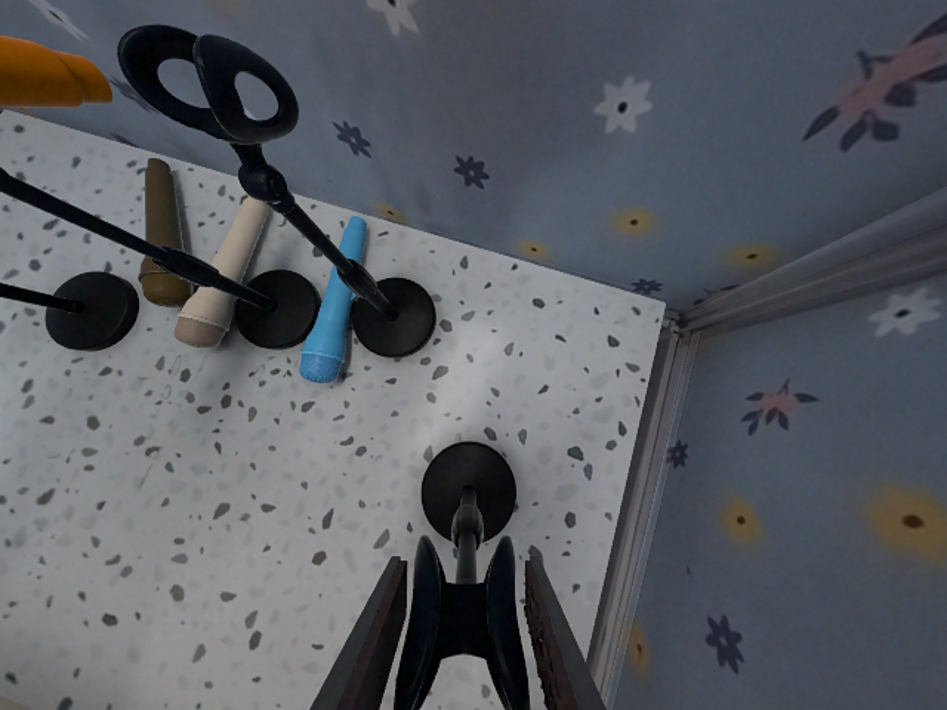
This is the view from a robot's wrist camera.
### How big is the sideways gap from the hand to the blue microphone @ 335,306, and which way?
My estimate is 17.3 centimeters left.

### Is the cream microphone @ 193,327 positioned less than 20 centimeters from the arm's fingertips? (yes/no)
No

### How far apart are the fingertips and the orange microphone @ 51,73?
I'd put it at 35.1 centimeters.

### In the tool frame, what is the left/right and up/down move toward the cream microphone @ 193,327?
It's 34.1 centimeters left and 14.2 centimeters up.

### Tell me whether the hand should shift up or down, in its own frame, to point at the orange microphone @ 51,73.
You'd move up.

